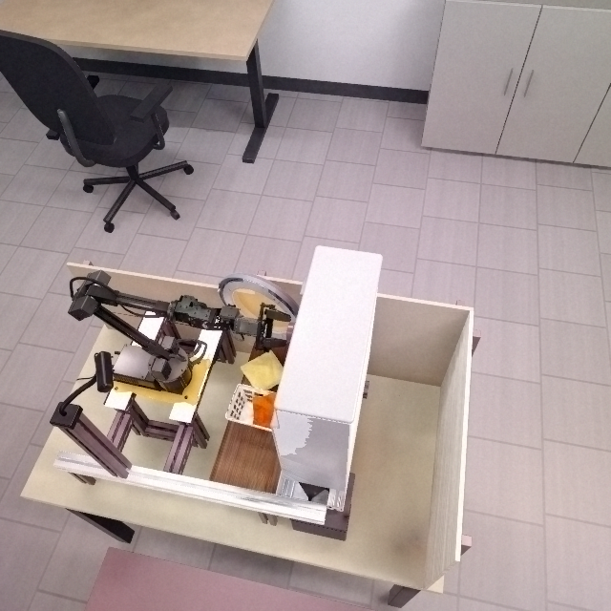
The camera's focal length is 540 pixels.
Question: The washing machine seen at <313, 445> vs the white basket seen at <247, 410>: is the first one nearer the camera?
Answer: Yes

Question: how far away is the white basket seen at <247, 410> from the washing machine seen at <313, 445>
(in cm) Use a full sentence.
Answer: The real-world distance between the washing machine seen at <313, 445> and the white basket seen at <247, 410> is approximately 43 centimeters.

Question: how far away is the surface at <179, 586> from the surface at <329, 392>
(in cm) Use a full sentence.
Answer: The Euclidean distance from the surface at <329, 392> to the surface at <179, 586> measures 76 centimeters.

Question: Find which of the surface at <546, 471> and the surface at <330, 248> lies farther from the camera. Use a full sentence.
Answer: Of the surface at <546, 471> and the surface at <330, 248>, the one farther from the camera is the surface at <546, 471>.

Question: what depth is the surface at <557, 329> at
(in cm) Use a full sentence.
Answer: The estimated depth of the surface at <557, 329> from the camera is 256 centimeters.

